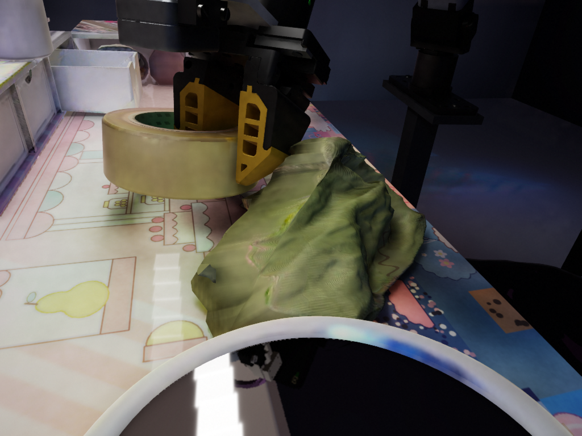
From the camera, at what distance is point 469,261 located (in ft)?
2.33

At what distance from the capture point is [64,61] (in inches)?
21.70

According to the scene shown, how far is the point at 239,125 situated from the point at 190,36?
0.07 meters

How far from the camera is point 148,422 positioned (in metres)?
0.14

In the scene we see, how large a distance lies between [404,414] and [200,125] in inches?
8.42

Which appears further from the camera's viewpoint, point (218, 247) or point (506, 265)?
point (506, 265)

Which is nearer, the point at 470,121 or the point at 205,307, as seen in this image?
the point at 205,307

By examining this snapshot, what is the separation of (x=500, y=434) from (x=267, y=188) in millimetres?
196

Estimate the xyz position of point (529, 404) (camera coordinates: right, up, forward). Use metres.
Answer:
(0.082, -0.064, 0.139)

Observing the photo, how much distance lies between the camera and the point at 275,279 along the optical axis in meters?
0.22

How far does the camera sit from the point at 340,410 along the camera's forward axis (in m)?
0.14

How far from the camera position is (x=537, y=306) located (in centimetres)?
61.9

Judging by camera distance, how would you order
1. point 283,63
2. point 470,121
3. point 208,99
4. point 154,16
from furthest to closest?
point 470,121 > point 208,99 > point 283,63 > point 154,16

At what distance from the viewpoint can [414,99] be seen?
25.56 inches

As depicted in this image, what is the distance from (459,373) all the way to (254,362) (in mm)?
79

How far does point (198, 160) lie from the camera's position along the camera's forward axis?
0.26 metres

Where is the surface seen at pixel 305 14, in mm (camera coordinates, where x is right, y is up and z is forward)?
(10, 137, 270)

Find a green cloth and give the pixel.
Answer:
[325, 222]
